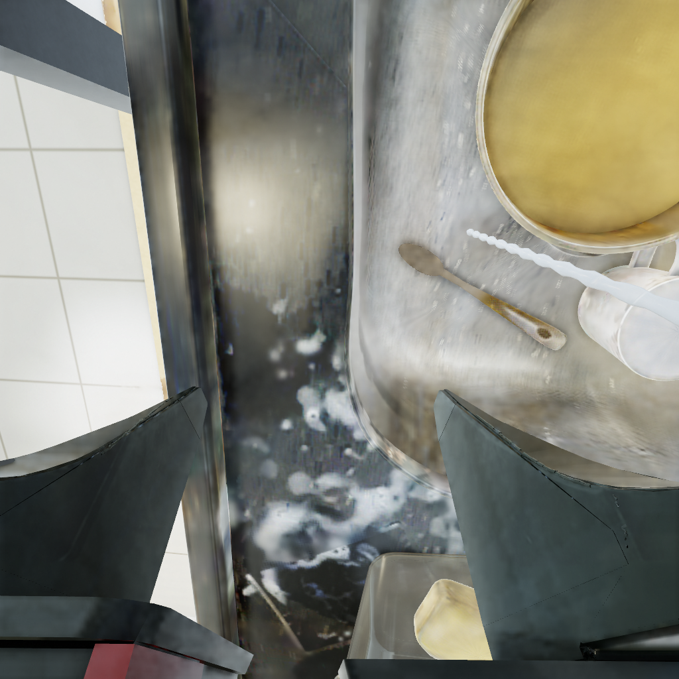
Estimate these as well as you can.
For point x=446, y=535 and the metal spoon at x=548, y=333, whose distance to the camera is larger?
metal spoon at x=548, y=333
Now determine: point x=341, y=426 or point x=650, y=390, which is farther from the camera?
point x=650, y=390
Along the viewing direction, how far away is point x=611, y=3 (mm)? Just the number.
265
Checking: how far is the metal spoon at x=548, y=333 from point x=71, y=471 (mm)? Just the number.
406
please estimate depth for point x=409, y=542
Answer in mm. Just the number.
277
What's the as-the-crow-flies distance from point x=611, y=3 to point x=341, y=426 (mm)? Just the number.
326
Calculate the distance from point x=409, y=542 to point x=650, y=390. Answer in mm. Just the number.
283
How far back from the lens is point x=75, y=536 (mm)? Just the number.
81
